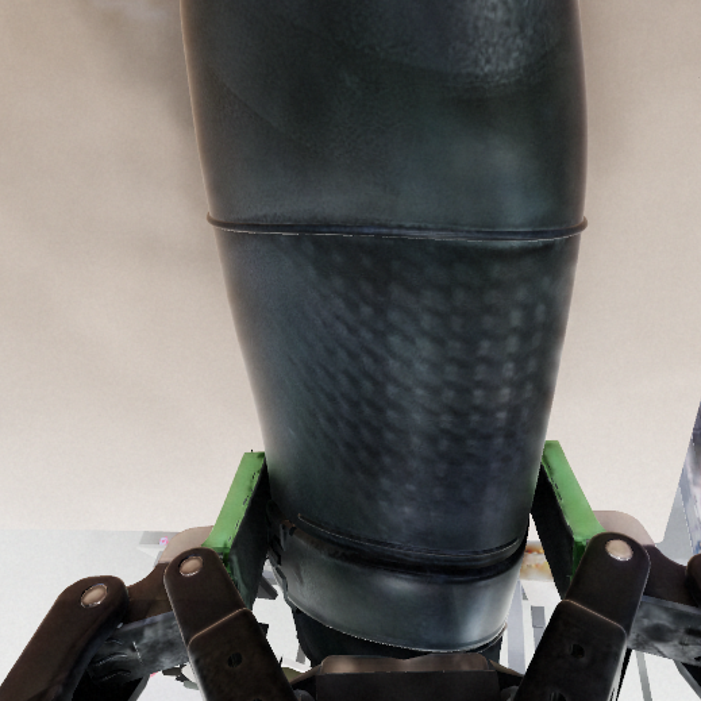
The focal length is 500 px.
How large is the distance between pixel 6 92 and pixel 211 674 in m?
0.142

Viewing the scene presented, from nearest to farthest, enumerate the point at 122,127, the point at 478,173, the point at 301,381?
the point at 478,173 → the point at 301,381 → the point at 122,127

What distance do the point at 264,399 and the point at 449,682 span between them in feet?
0.234

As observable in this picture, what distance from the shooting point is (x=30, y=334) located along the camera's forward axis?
220mm

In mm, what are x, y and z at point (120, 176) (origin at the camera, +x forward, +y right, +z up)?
(144, -65, 50)

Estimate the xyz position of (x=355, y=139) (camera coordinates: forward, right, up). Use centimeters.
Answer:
(7.5, 0.1, 3.2)

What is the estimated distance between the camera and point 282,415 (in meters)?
0.120

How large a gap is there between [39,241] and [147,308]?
0.132 feet

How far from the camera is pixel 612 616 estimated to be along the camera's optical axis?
9.1 centimetres

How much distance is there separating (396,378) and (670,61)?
86mm

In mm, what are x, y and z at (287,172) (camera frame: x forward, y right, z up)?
(85, -11, 31)

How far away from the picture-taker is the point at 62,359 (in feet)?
0.765

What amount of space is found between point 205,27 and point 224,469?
266mm

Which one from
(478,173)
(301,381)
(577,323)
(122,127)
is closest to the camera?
(478,173)

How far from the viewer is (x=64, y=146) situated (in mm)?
139

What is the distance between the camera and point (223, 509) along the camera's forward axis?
13.1 centimetres

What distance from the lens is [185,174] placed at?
0.140m

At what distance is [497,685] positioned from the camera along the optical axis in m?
0.086

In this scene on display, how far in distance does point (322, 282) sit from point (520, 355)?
0.134 feet

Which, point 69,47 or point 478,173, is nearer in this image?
point 478,173

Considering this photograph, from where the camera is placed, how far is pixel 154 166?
13.9cm

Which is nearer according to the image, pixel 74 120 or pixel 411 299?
pixel 411 299

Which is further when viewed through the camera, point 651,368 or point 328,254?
point 651,368
